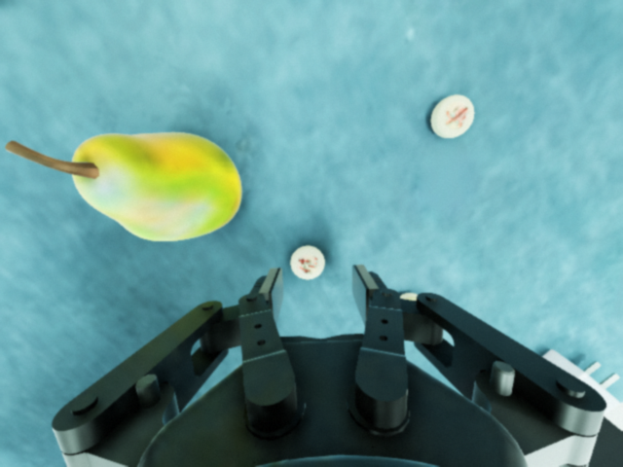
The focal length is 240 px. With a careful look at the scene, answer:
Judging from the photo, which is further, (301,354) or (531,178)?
(531,178)

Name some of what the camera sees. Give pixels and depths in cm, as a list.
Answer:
- small cream disc (311, 261): 18.0 cm
- pear (118, 183): 9.0 cm

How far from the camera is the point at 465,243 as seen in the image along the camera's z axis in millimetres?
187

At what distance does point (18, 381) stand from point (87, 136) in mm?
233

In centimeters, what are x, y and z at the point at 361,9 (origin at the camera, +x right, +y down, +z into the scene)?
(3.2, -14.3, 15.0)

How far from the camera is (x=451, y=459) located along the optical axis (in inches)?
1.85

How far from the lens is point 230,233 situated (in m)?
0.184

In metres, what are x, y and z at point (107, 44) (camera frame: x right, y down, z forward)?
(-0.133, -0.123, 0.154)

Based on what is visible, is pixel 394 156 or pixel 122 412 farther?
pixel 394 156

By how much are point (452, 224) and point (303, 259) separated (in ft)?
0.388

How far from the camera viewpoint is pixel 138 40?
154 mm

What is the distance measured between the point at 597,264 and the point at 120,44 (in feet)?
1.271

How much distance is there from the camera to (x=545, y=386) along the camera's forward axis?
0.061m

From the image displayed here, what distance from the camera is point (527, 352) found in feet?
0.236

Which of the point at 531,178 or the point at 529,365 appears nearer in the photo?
the point at 529,365

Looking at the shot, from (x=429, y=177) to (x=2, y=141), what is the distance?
12.07 inches

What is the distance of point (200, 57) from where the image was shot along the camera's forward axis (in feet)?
0.512

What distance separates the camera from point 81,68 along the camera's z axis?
0.515 ft
